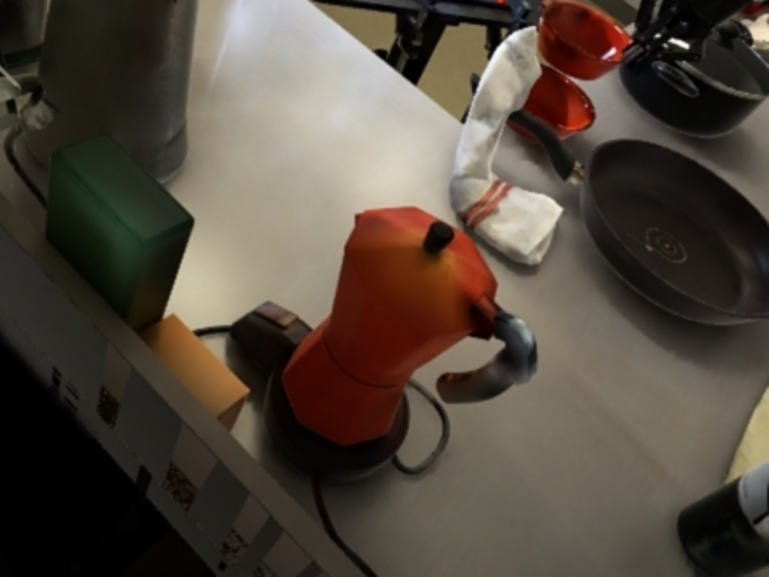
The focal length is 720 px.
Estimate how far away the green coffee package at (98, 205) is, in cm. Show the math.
Actual size ≈ 12.3 cm
Edges: (50, 155), (172, 284)
Size in pixels = √((172 − 50)² + (284 − 155)²) = 178 px
Distance from the camera = focal length × actual size ÷ size in pixels = 720 × 12.3 ÷ 178 = 49.8 cm
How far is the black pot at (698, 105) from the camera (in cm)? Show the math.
Actual size ≈ 10.1 cm
Edges: (672, 129), (695, 74)
Size in pixels = √((695 − 672)² + (129 − 74)²) = 60 px
Distance from the camera = focal length × actual size ÷ size in pixels = 720 × 10.1 ÷ 60 = 121.2 cm
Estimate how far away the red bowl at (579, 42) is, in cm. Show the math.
Actual size ≈ 13.1 cm
Edges: (540, 22), (623, 63)
Size in pixels = √((623 − 540)² + (63 − 22)²) = 93 px
Distance from the camera = focal length × actual size ÷ size in pixels = 720 × 13.1 ÷ 93 = 101.4 cm
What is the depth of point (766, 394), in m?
0.851
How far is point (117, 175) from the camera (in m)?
0.486
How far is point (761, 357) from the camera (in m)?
0.904
